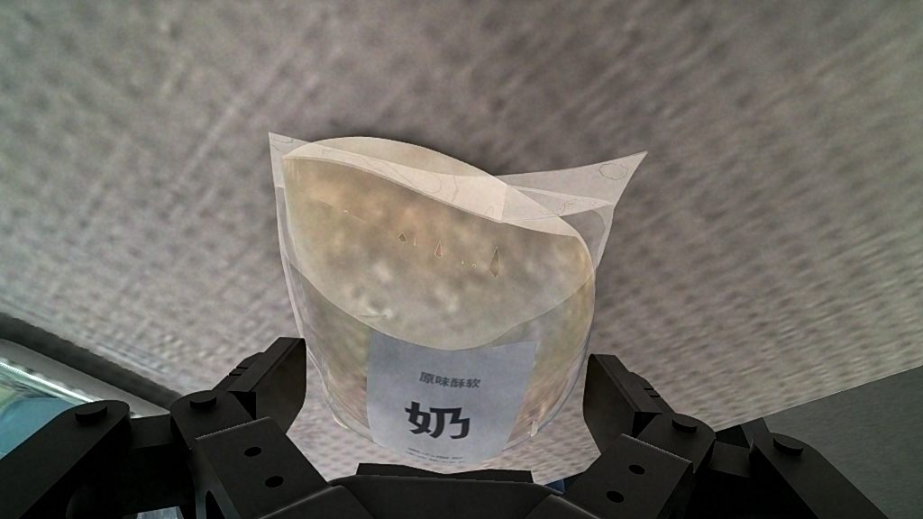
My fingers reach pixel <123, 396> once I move 15cm left, 4cm down and 7cm forward.
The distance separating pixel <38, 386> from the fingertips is 17cm.
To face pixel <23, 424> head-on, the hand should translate 19cm left and 5cm down.
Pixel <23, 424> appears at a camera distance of 22cm.
